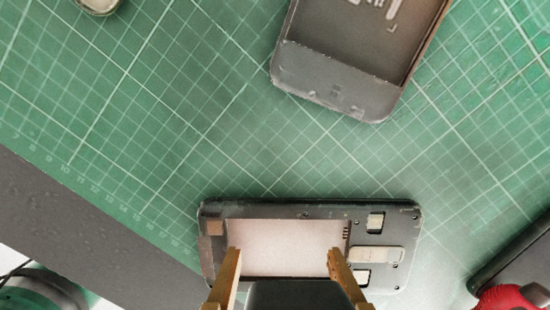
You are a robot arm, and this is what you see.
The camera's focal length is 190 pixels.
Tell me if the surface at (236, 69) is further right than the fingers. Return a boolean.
False
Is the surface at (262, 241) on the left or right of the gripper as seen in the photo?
Left.
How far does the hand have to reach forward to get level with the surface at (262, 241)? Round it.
1 centimetre.
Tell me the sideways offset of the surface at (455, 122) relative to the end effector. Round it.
Right by 10 centimetres.
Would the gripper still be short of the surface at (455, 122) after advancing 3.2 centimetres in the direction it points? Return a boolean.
False
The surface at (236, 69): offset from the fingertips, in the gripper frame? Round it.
The gripper should go 3 centimetres to the left, 11 centimetres up and 1 centimetre forward.
